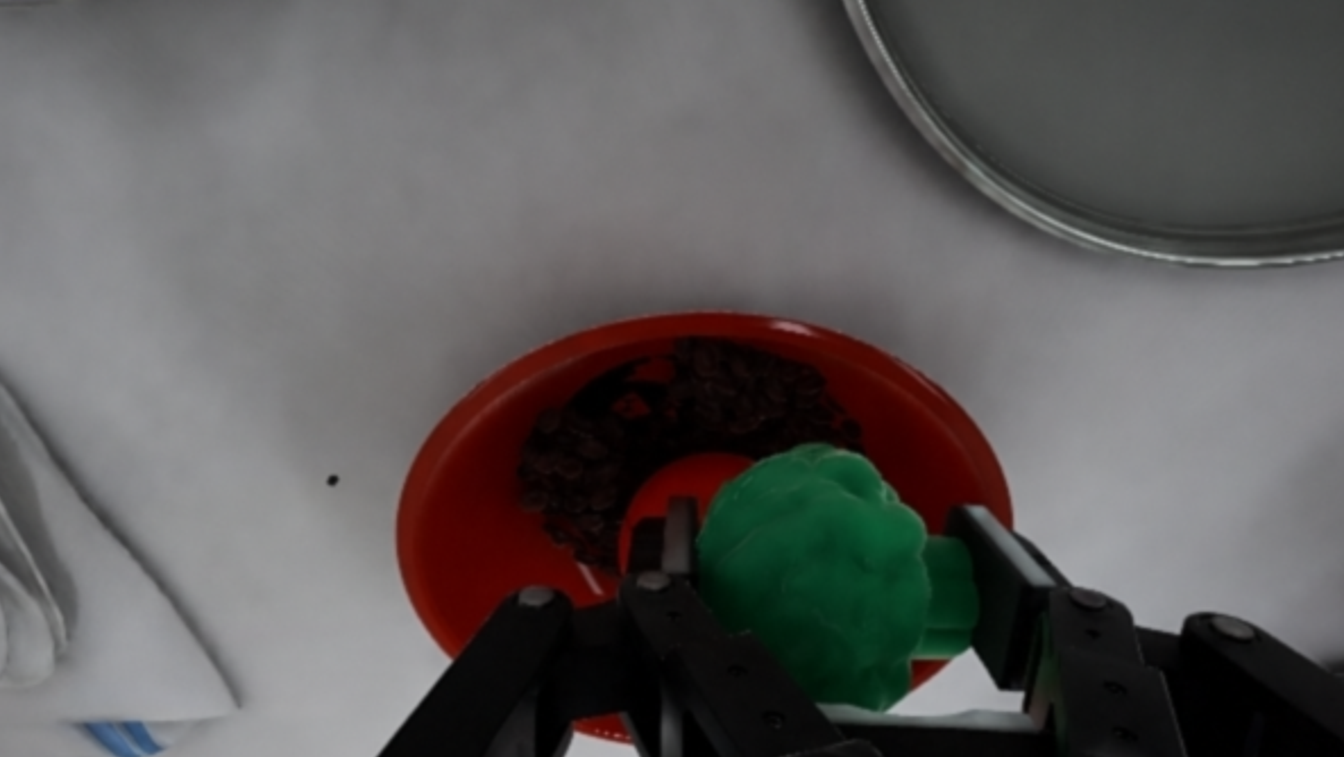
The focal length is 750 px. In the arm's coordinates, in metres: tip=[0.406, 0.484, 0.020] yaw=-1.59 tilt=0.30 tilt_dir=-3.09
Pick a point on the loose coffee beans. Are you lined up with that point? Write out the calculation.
Loose coffee beans: at (710, 390)
Where the gripper would land: (785, 396)
Error right in the picture ≈ -0.021 m
Error up in the picture ≈ 0.000 m
Picture right, in the arm's axes = (cos(yaw), sin(yaw)) = (cos(-1.59), sin(-1.59)) = (-0.019, -1.000)
Picture up, in the arm's axes = (-sin(yaw), cos(yaw)) = (1.000, -0.019)
Move = error right × picture right + error up × picture up = -0.021 × (-0.019, -1.000) + 0.000 × (1.000, -0.019) = (0.000, 0.021) m
Target = tip + move = (0.406, 0.484) + (0.000, 0.021) = (0.406, 0.505) m
Distance to move = √(0.000² + 0.021²) = 0.021 m
Lined up (within 0.02 m)? 0.021 ≥ 0.02, so no
